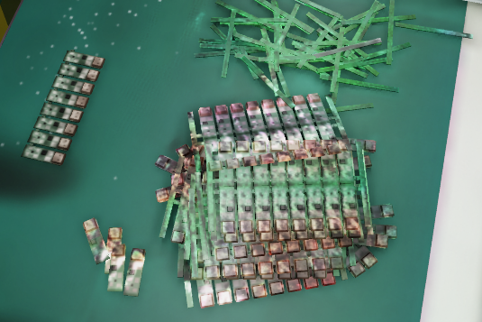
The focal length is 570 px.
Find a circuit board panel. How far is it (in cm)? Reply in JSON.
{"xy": [322, 124], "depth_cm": 41.9}
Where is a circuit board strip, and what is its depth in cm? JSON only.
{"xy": [51, 155], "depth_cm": 42.7}
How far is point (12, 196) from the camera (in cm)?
41.7
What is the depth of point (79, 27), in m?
0.470
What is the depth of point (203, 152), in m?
0.417
